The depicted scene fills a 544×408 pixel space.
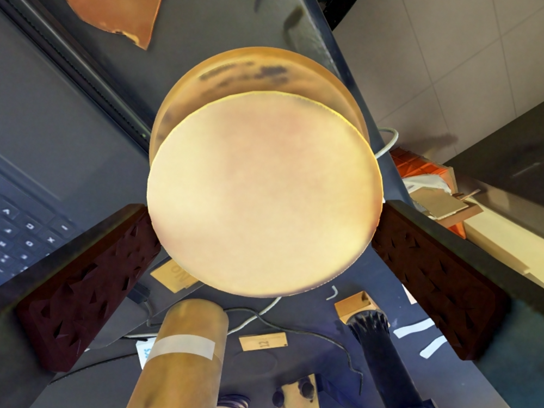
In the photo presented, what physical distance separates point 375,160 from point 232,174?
0.040m

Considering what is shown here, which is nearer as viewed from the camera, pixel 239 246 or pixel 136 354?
pixel 239 246

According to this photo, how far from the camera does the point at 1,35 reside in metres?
0.133

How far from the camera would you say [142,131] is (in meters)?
0.175

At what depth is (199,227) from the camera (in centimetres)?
7.0

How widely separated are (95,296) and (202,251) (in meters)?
0.032

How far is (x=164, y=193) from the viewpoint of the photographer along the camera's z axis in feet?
0.212

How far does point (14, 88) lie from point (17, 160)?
54mm

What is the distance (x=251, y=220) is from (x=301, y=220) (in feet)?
0.052

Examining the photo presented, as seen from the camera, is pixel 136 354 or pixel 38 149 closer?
pixel 38 149

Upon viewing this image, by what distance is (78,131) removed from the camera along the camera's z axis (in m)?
0.159

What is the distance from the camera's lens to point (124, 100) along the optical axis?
0.166 meters

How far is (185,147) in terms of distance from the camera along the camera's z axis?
0.058 meters

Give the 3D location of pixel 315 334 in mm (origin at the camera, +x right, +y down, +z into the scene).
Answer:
(62, 187, 316)

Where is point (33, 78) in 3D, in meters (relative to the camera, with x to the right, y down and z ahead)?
(-0.154, -0.081, 0.143)

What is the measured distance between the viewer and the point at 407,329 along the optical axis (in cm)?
33.7

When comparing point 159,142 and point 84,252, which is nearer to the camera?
point 84,252
